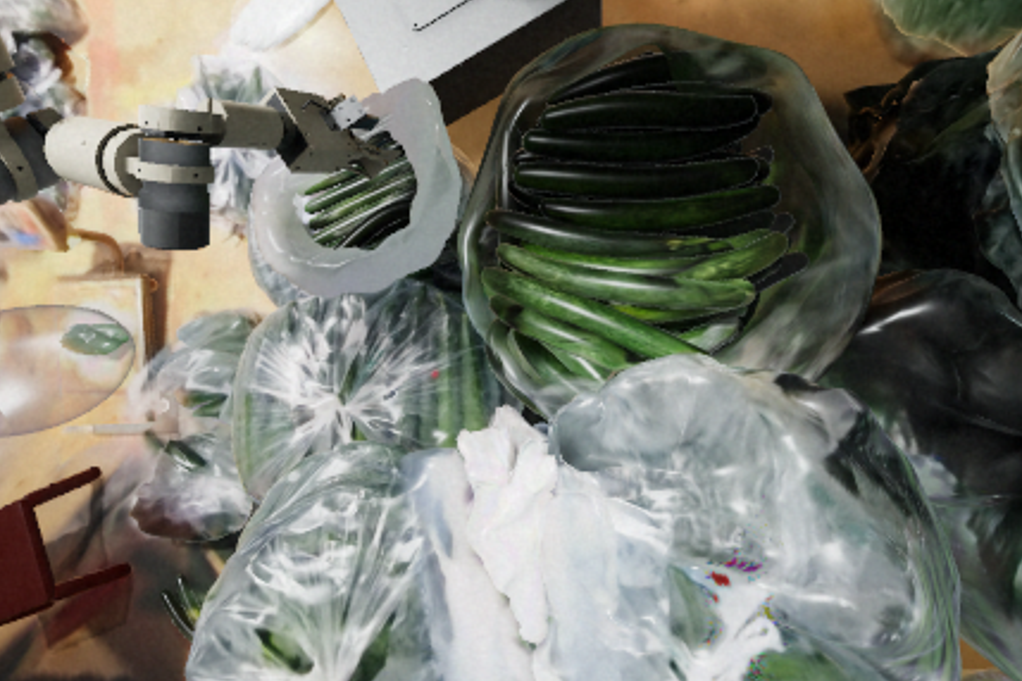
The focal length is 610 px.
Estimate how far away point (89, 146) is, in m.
0.558
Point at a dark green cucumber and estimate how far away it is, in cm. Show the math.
Position in the image: (730, 105)
Opposite edges: (543, 110), (756, 110)
Span in the image = 756 - 543 = 213 px
True span ~ 24.2 cm
Depth = focal length * true span / span in the image = 610 * 24.2 / 213 = 69.3 cm
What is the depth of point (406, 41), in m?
1.283
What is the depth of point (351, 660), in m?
0.722
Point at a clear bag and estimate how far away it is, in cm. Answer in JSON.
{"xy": [17, 377], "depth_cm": 139.5}
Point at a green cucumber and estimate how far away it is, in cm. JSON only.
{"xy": [630, 336], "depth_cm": 68.8}
